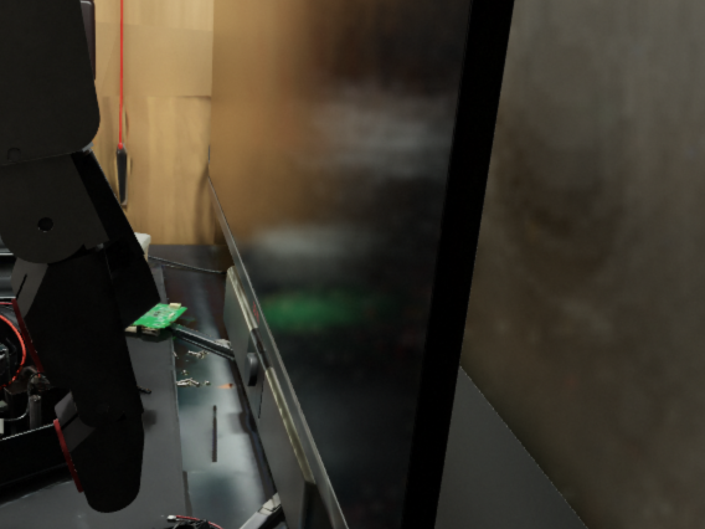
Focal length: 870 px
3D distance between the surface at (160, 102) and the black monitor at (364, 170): 698 mm
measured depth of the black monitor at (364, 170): 395 mm
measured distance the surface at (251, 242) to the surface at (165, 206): 403 mm
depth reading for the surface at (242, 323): 769 mm
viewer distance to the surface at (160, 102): 1037 mm
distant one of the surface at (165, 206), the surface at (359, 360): the surface at (165, 206)
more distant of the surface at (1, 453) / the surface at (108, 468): the surface at (1, 453)
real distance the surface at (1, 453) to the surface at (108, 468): 207 mm
